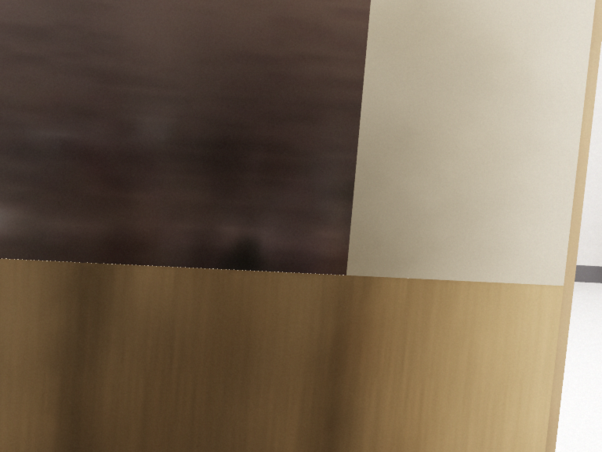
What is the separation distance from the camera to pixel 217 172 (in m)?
1.141

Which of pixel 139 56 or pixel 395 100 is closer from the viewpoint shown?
pixel 139 56

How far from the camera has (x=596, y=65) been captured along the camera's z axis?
48.74 inches

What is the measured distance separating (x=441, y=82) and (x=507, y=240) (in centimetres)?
21.7

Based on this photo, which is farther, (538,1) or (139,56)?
(538,1)

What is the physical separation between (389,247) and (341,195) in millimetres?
91

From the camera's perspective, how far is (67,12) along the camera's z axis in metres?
1.082

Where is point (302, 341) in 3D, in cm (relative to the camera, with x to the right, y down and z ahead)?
(0.1, 14.0, 118.8)

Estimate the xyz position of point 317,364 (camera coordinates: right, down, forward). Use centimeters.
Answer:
(2.0, 16.9, 119.6)

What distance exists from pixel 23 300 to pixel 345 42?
18.78 inches

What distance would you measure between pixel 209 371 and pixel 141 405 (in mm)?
89

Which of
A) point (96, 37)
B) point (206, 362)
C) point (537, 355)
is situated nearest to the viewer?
point (96, 37)

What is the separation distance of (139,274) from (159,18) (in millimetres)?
293

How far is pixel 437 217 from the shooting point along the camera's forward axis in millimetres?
1209

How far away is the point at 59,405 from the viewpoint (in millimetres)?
1131

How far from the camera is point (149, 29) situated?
3.624ft

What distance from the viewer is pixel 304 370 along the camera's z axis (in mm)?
1193

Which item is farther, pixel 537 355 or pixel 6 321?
pixel 537 355

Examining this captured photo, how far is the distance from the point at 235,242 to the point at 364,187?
0.559ft

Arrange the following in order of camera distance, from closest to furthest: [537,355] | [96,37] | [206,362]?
[96,37] → [206,362] → [537,355]

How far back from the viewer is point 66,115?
109.5 cm

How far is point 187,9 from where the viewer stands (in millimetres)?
1112

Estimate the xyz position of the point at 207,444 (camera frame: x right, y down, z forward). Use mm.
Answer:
(-113, 263, 1176)
